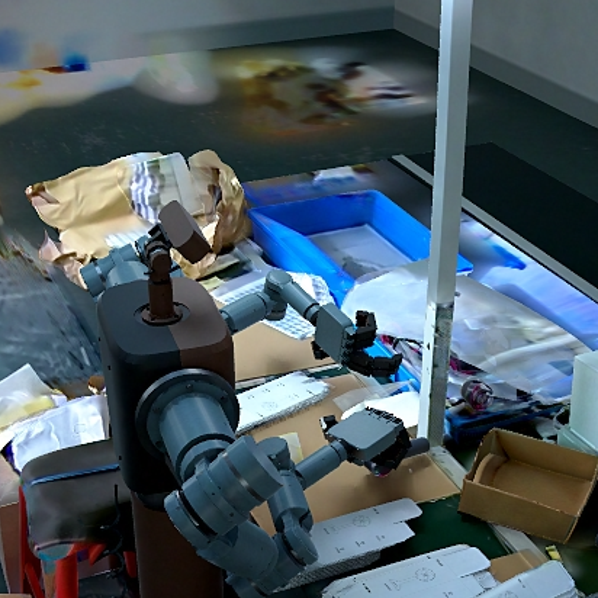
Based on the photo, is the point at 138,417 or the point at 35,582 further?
the point at 35,582

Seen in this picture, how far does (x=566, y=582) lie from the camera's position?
1.932 meters

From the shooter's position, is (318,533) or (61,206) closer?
(318,533)

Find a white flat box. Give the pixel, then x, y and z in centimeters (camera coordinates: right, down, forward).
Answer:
(328, 546), at (5.4, 45.0, 214.2)

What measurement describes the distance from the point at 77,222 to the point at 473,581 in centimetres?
192.0

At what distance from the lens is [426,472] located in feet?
7.854

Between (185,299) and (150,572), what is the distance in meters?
0.514

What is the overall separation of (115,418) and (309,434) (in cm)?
63.9

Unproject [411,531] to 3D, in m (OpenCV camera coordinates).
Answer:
(0.208, 0.431, 2.178)

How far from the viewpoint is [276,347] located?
286.4 centimetres

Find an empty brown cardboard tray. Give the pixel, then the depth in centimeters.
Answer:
[533,476], 237.3 centimeters

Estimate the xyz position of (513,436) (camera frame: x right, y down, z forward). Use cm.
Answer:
(43.9, 28.1, 241.6)

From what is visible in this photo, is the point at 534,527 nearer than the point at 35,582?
Yes

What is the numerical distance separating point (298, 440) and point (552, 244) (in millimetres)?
1297

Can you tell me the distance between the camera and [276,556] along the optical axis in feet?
6.073

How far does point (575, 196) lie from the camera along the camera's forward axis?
3.739 metres

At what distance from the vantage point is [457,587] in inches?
77.20

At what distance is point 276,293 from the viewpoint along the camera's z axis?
8.881 feet

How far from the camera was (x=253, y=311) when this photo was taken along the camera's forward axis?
2643 millimetres
